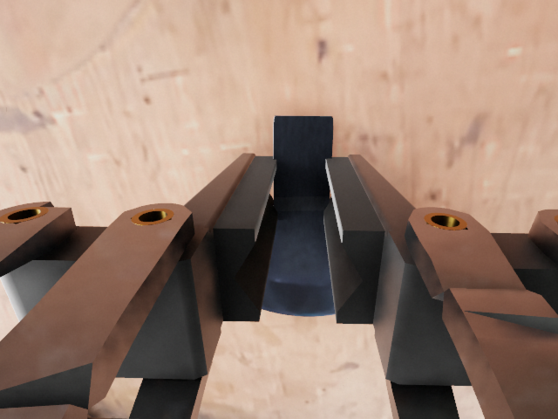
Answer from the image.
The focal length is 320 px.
### Which of the surface at x=323, y=87 and the surface at x=368, y=202 is at the greater distance from the camera?
(a) the surface at x=323, y=87 (b) the surface at x=368, y=202
a

### Need depth of the surface at x=105, y=217 from the camera.
(a) 29.2 cm (b) 2.9 cm (c) 13.5 cm (d) 6.2 cm
c

### What's the distance from my viewpoint to the surface at x=162, y=17?
(a) 10.4 cm (b) 15.7 cm
a

### Tell me the distance from the viewpoint to the surface at x=527, y=91.
(a) 34.8 cm (b) 18.9 cm (c) 10.2 cm
c

